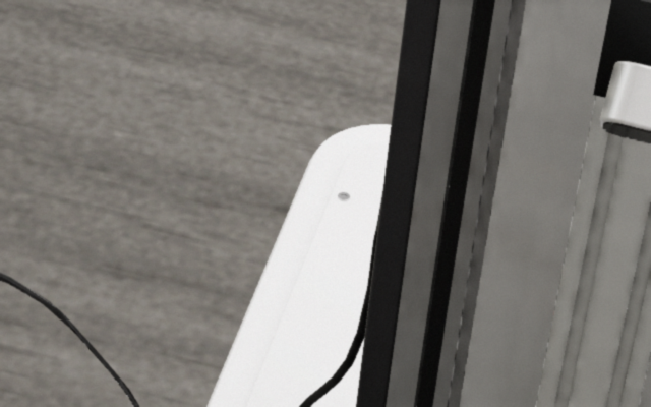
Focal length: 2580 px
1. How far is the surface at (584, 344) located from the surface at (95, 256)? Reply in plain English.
~158 cm
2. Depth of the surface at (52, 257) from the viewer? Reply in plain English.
It's roughly 250 cm from the lens.
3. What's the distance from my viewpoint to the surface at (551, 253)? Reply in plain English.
That's 106 cm.
